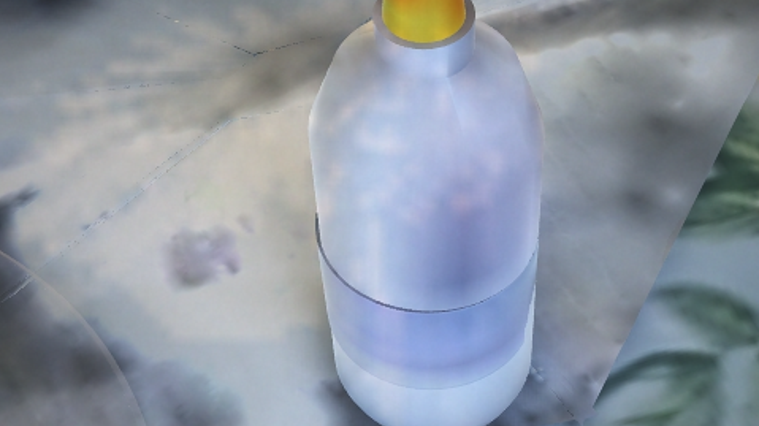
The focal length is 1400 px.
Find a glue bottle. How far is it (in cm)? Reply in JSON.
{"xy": [457, 110], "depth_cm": 25.3}
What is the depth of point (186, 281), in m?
0.359
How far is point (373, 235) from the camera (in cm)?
27.1
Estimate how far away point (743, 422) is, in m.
0.329
